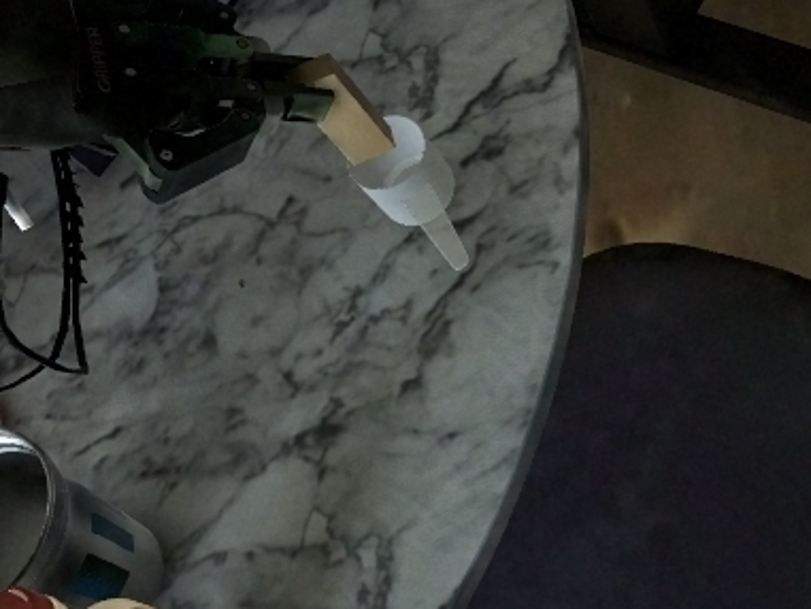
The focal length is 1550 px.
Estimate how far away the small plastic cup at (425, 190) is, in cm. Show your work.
Actual span ≈ 4.3 cm
Endpoints: (395, 221), (448, 167)
Span in pixels = √((448 - 395)² + (221 - 167)²) = 76 px
Distance = focal length × actual span / span in pixels = 1550 × 4.3 / 76 = 87.7 cm
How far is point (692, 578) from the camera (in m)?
1.05
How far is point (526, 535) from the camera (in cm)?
108.1
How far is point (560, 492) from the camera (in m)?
1.09
